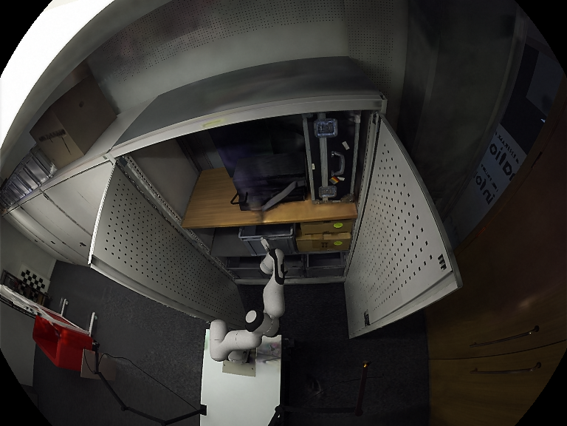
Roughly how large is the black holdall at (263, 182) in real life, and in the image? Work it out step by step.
Physical size ≈ 47.9 cm
Endpoints: (234, 186), (306, 178)
Size in the image = √((306 − 234)² + (186 − 178)²) = 72 px
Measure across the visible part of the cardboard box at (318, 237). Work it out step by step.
Physical size ≈ 41.0 cm
Endpoints: (296, 237), (351, 237)
Size in the image = 351 − 296 = 55 px
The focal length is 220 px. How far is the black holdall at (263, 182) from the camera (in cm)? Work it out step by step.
Depth = focal length × physical size / size in the image = 220 × 47.9 / 72 = 146.4 cm
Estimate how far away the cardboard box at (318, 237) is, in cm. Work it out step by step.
Depth = focal length × physical size / size in the image = 220 × 41.0 / 55 = 164.0 cm
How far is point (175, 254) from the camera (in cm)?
121.5
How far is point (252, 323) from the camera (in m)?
0.916
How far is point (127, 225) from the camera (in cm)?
81.6
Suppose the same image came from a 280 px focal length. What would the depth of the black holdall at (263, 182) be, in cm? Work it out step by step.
Depth = focal length × physical size / size in the image = 280 × 47.9 / 72 = 186.3 cm
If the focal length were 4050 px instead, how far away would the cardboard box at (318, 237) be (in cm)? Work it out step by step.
Depth = focal length × physical size / size in the image = 4050 × 41.0 / 55 = 3019.1 cm
